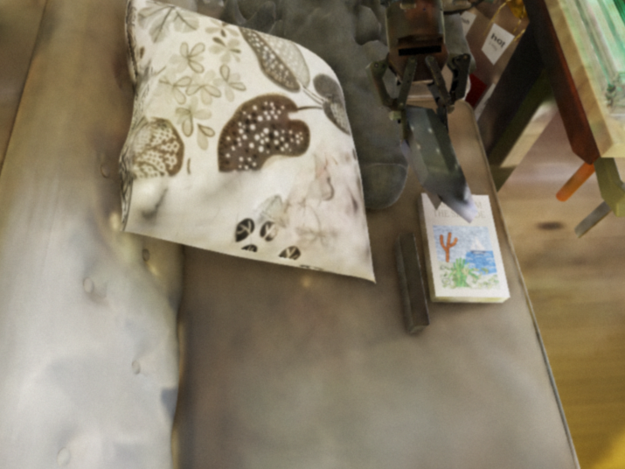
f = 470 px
Report the depth value at the patterned pillow located at <232, 157>.
a) 971 millimetres b) 637 millimetres c) 418 millimetres
b)

What is the range offset of pixel <583, 289> behind pixel <513, 406>?
a) 1644 millimetres b) 582 millimetres c) 2763 millimetres d) 978 millimetres
b)

Where along the depth axis is pixel <343, 360>, counting from the camera?
a) 364 millimetres b) 1532 millimetres c) 3145 millimetres d) 746 millimetres
d)

